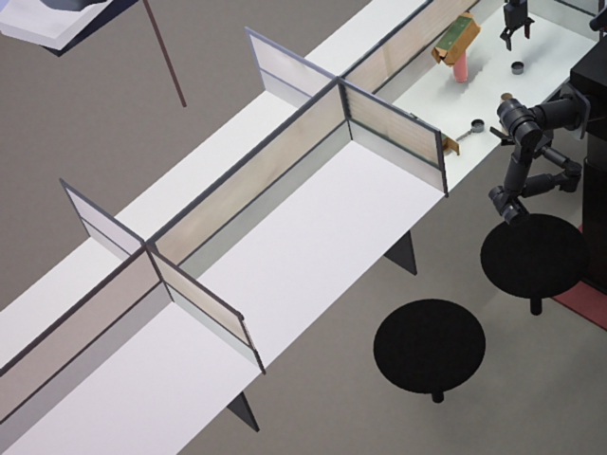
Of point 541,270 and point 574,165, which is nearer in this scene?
point 574,165

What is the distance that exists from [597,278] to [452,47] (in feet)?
3.810

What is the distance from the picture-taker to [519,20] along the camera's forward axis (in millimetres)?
4320

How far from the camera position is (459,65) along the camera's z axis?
4.465 m

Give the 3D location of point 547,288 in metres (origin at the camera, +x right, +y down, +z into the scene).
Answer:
(0.943, 0.236, 4.206)

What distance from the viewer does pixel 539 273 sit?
13.955 ft

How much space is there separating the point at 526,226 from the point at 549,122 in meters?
0.860

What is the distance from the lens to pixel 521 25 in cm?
436.0

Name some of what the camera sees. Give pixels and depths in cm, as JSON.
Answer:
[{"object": "black round disc", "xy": [544, 255], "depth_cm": 429.9}]

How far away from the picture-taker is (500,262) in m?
4.323

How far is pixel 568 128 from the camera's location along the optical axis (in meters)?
3.718

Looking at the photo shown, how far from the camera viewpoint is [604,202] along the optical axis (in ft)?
13.770

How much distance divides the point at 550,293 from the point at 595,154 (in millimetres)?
566

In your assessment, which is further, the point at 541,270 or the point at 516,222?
the point at 541,270

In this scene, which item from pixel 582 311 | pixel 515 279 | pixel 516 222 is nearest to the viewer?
pixel 516 222

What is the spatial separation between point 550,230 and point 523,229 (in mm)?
109

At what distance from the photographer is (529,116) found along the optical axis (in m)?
3.602

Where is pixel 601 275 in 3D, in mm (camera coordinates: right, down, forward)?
(1249, 201, 4559)
